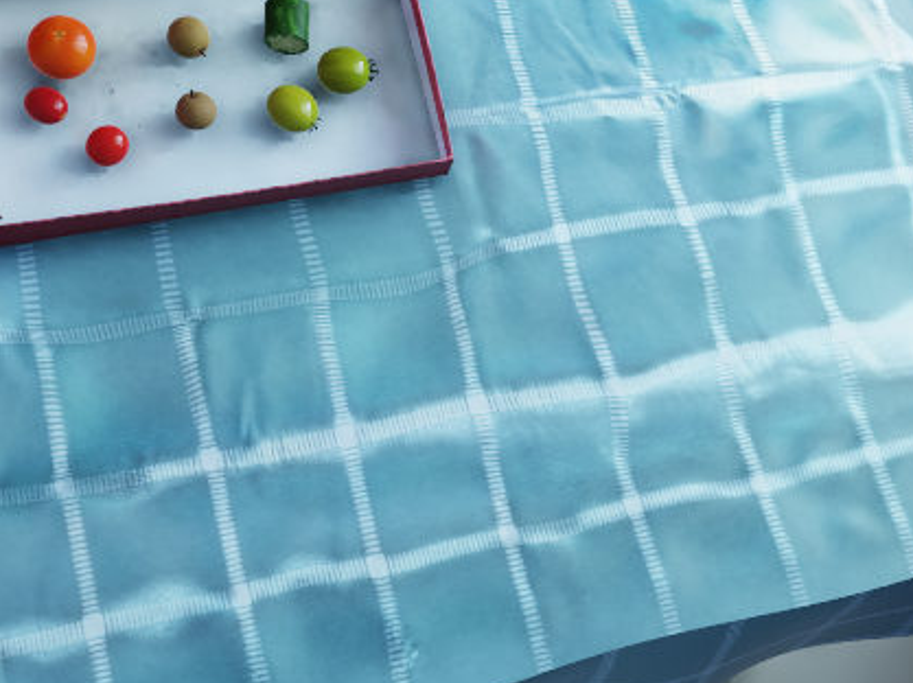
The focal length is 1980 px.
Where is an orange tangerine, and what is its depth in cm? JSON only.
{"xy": [49, 40], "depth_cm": 130.2}
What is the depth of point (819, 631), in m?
1.475
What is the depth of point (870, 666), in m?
1.980
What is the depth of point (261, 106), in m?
1.364
